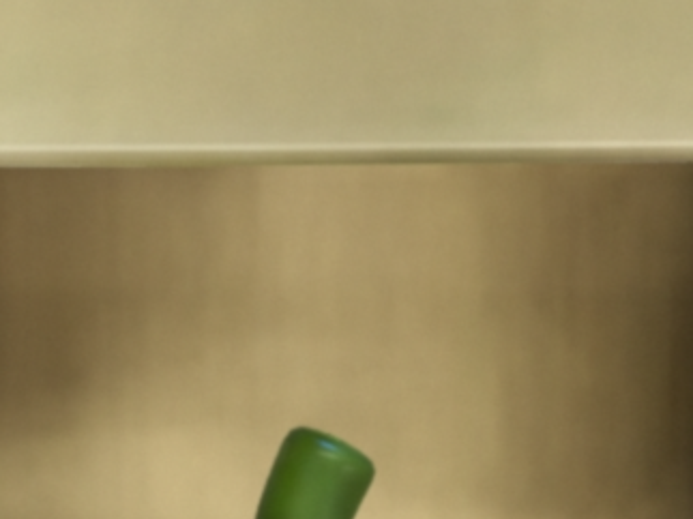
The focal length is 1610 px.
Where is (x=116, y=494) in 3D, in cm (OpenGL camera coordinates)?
(-3.0, -3.0, -20.7)

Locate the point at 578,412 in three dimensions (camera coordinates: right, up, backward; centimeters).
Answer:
(2.9, -2.0, -20.5)

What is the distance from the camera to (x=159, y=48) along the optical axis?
4.02 inches

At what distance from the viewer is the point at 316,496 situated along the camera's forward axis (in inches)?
3.88

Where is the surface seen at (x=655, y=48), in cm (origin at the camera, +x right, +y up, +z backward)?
(1.9, 1.3, -10.2)

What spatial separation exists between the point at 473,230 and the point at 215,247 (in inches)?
1.27

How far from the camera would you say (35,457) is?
206mm

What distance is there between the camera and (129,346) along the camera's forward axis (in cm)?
20.3

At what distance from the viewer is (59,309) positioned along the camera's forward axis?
0.663 feet

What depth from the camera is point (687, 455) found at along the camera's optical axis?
0.677ft

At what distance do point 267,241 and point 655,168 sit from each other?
4.9 centimetres

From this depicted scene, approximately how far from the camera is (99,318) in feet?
0.664

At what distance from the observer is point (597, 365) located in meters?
0.204

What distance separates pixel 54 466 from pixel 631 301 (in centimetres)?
7.6

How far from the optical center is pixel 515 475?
0.207m

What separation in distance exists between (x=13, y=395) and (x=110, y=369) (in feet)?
0.042
